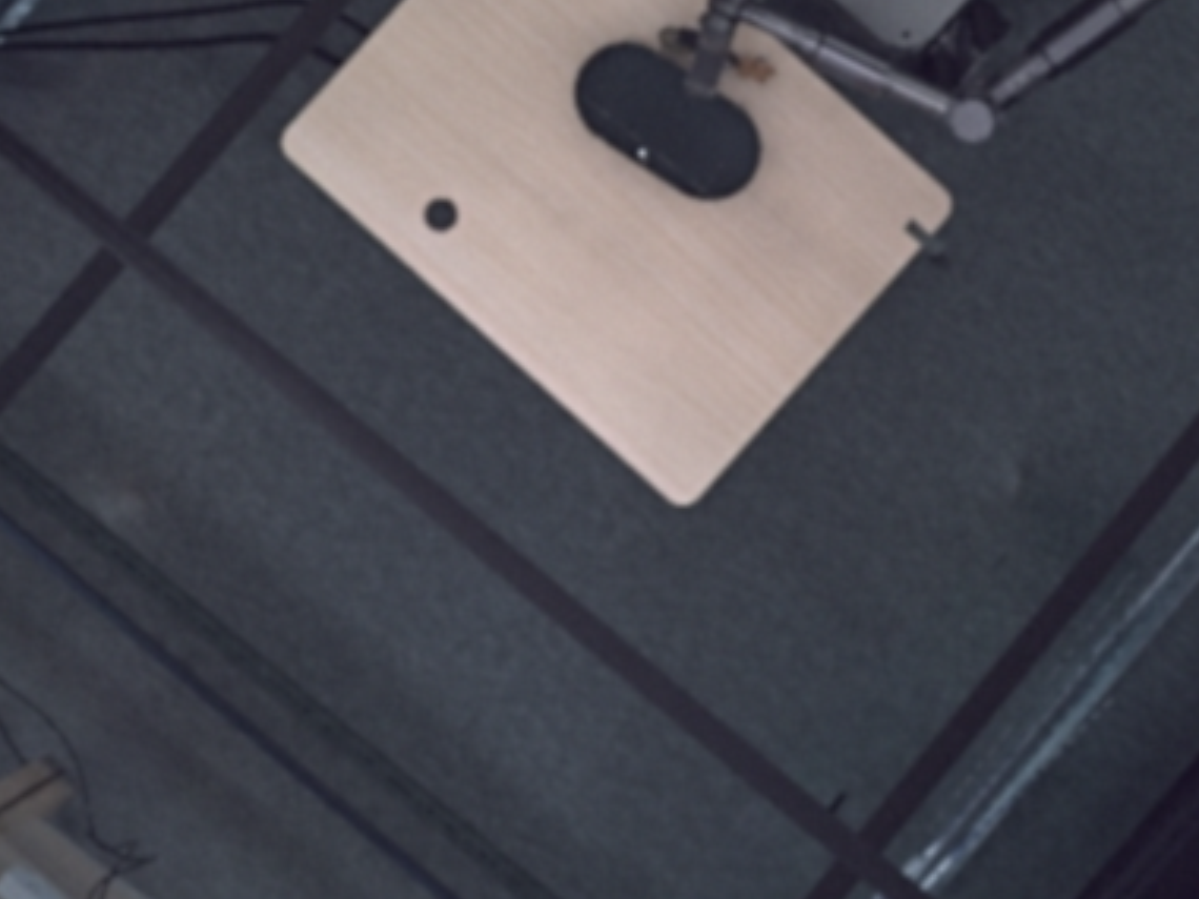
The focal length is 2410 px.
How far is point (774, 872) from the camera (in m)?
4.191
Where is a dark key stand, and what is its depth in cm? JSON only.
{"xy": [727, 140], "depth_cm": 351.9}
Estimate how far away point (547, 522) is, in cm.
422.4
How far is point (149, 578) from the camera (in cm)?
416.5
